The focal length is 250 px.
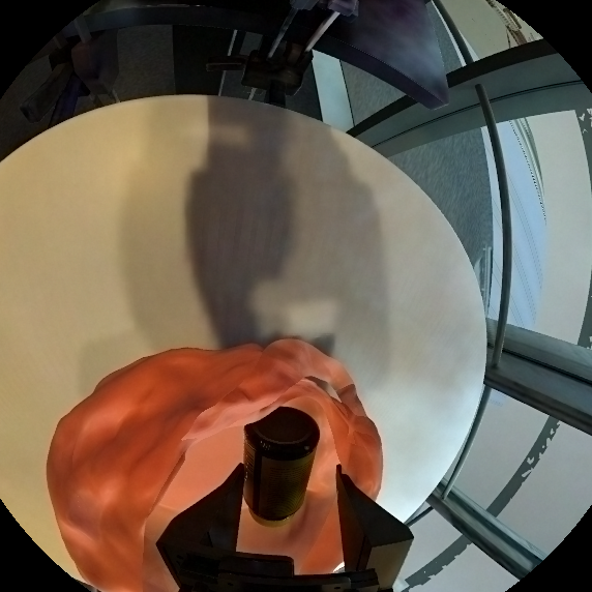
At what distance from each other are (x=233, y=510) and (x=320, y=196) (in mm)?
205

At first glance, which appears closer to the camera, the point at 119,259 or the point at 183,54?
the point at 119,259

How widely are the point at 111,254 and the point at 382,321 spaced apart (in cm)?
19.8

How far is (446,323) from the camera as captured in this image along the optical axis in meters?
0.236

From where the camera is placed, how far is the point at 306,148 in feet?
0.468

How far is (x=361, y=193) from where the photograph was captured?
0.164 metres

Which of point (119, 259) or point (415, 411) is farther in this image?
point (415, 411)

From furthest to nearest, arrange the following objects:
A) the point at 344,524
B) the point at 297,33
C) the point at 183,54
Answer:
the point at 183,54, the point at 297,33, the point at 344,524

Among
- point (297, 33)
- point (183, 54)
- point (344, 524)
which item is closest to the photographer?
point (344, 524)

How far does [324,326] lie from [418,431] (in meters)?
0.229

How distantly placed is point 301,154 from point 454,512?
1510mm

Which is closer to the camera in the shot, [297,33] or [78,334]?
[78,334]

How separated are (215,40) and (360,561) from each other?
1.590ft

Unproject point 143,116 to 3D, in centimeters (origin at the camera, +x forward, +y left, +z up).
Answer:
(9.9, 9.0, 10.6)

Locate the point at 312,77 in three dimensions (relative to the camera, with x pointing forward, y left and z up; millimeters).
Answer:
(1090, -94, 1337)

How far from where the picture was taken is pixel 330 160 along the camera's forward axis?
0.151 metres

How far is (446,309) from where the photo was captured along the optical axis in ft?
0.757

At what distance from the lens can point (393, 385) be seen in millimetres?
217

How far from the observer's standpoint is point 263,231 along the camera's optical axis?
0.469 ft

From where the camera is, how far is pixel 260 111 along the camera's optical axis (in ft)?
0.412

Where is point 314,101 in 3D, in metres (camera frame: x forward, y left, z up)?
(1.131, -0.103, 1.134)

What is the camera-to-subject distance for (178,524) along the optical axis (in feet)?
0.231

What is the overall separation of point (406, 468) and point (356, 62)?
20.20 inches
